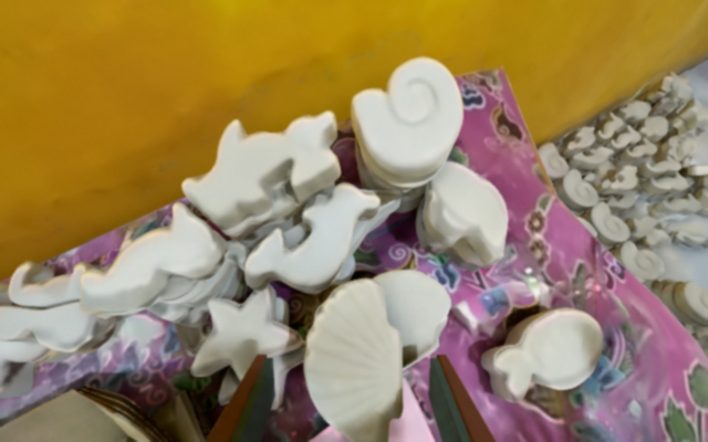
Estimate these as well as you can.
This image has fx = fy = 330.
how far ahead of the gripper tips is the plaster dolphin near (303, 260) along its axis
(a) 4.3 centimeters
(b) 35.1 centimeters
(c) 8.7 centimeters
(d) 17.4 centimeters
a
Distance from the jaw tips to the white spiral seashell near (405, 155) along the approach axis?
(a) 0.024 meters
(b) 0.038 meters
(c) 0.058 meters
c
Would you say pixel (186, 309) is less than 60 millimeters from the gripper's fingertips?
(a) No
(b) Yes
a
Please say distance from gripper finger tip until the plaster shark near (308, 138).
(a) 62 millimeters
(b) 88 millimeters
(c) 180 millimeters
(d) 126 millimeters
d
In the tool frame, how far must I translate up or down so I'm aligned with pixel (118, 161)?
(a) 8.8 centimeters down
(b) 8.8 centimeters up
b
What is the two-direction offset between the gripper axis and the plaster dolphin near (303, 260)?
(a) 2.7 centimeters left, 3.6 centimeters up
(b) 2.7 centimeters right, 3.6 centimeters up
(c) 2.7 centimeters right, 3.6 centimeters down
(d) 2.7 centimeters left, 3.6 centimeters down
a
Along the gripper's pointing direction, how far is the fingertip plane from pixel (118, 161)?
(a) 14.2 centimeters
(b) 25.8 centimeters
a
